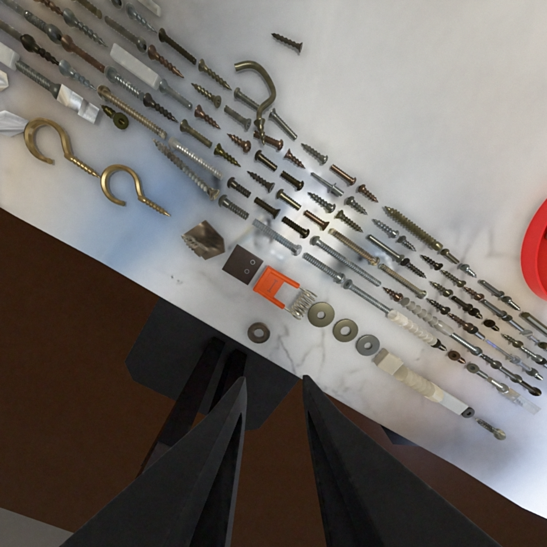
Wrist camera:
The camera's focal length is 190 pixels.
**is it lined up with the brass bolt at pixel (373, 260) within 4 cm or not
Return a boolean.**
false

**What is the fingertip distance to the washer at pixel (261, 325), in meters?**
approx. 0.054 m

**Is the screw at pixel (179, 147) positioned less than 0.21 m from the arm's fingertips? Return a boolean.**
true

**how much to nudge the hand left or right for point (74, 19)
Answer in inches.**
left by 4.2 in

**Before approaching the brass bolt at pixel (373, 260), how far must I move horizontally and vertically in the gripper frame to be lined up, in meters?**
right by 0.070 m and up by 0.057 m

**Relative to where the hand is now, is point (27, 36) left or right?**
left

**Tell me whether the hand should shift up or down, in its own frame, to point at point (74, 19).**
up

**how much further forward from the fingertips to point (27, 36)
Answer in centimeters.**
approx. 4.8 cm

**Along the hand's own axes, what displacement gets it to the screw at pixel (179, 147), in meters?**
left by 0.057 m, up by 0.126 m and forward by 0.049 m

